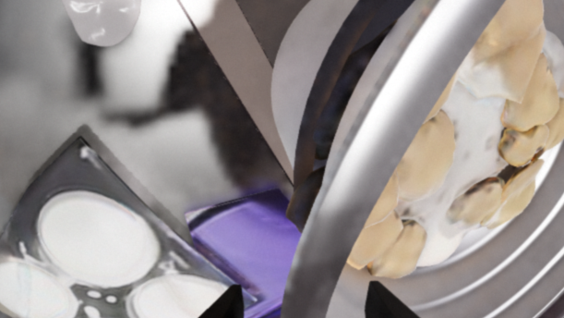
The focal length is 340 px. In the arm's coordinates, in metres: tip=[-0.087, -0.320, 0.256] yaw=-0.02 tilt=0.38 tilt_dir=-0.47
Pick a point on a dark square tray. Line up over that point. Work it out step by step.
Dark square tray: pixel (95, 294)
Spot straight below the gripper: (217, 89)
Error right in the picture ≈ -0.182 m
Error up in the picture ≈ -0.202 m
Picture right, in the arm's axes = (cos(yaw), sin(yaw)) = (cos(-0.02), sin(-0.02)) = (1.000, -0.020)
Picture up, in the arm's axes = (-sin(yaw), cos(yaw)) = (0.020, 1.000)
Move = error right × picture right + error up × picture up = -0.182 × (1.000, -0.020) + (-0.202) × (0.020, 1.000) = (-0.186, -0.198) m
Goal = tip + move = (-0.087, -0.320) + (-0.186, -0.198) = (-0.273, -0.518) m
Distance to move = √((-0.186)² + (-0.198)²) = 0.272 m
Lined up before the move (within 0.02 m)? 0.272 ≥ 0.02, so no
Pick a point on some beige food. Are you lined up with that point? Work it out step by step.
Beige food: pixel (403, 260)
Spot straight below the gripper: (217, 89)
Error right in the picture ≈ 0.109 m
Error up in the picture ≈ -0.092 m
Picture right, in the arm's axes = (cos(yaw), sin(yaw)) = (cos(-0.02), sin(-0.02)) = (1.000, -0.020)
Picture up, in the arm's axes = (-sin(yaw), cos(yaw)) = (0.020, 1.000)
Move = error right × picture right + error up × picture up = 0.109 × (1.000, -0.020) + (-0.092) × (0.020, 1.000) = (0.107, -0.094) m
Goal = tip + move = (-0.087, -0.320) + (0.107, -0.094) = (0.020, -0.414) m
Distance to move = √(0.107² + (-0.094)²) = 0.142 m
Lined up (within 0.02 m)? 0.142 ≥ 0.02, so no
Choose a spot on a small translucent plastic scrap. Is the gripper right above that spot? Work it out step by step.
Small translucent plastic scrap: pixel (98, 4)
Spot straight below the gripper: (217, 89)
Error right in the picture ≈ -0.093 m
Error up in the picture ≈ 0.092 m
Picture right, in the arm's axes = (cos(yaw), sin(yaw)) = (cos(-0.02), sin(-0.02)) = (1.000, -0.020)
Picture up, in the arm's axes = (-sin(yaw), cos(yaw)) = (0.020, 1.000)
Move = error right × picture right + error up × picture up = -0.093 × (1.000, -0.020) + 0.092 × (0.020, 1.000) = (-0.091, 0.094) m
Goal = tip + move = (-0.087, -0.320) + (-0.091, 0.094) = (-0.178, -0.226) m
Distance to move = √((-0.091)² + 0.094²) = 0.131 m
Lined up (within 0.02 m)? 0.131 ≥ 0.02, so no
